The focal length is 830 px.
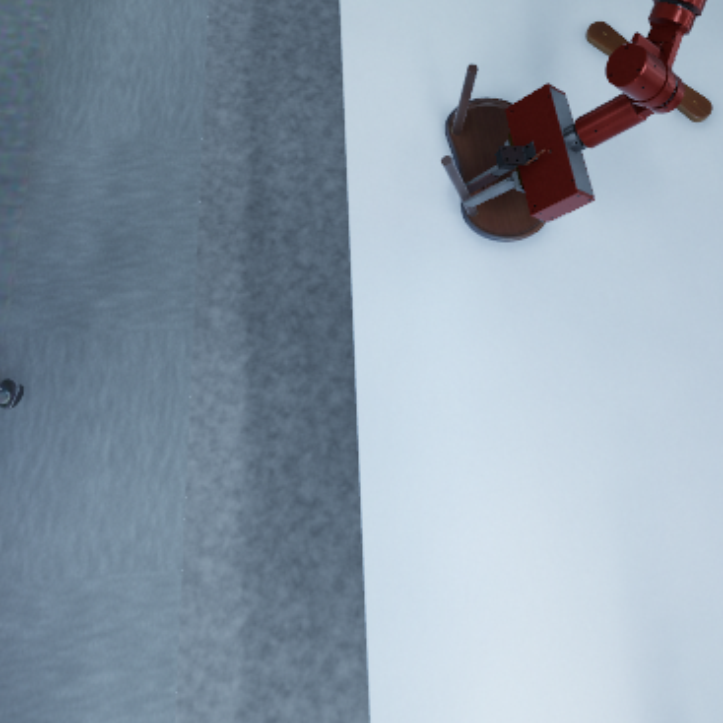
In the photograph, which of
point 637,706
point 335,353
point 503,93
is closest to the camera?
point 637,706

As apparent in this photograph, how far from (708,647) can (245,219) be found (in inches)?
54.30

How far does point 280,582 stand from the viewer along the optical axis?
1.82 metres

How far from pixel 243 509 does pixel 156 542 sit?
0.588 ft

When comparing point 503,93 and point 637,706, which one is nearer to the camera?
point 637,706

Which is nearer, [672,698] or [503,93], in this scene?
[672,698]

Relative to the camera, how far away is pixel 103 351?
1937 millimetres

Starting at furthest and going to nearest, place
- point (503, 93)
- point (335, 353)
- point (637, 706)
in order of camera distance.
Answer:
point (335, 353) > point (503, 93) > point (637, 706)

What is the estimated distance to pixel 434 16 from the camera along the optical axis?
1.30 metres

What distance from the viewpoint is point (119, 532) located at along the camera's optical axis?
6.046 ft

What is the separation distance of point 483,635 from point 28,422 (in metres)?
1.20

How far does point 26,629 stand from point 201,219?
2.979ft

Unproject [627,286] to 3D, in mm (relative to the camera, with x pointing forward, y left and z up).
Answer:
(1182, -388, 110)

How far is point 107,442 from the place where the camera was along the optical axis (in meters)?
1.89

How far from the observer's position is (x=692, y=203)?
48.03 inches

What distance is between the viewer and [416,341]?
115.4 centimetres

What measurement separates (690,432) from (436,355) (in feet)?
1.18

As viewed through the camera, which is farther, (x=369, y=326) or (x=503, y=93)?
(x=503, y=93)

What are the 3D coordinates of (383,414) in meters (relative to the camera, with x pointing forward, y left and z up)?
(1.128, -0.032, -0.063)

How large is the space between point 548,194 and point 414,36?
443mm

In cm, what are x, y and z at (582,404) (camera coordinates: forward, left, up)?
(113.7, -30.1, -5.4)

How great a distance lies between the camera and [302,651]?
1.79 metres

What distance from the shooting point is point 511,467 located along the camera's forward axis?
1114mm
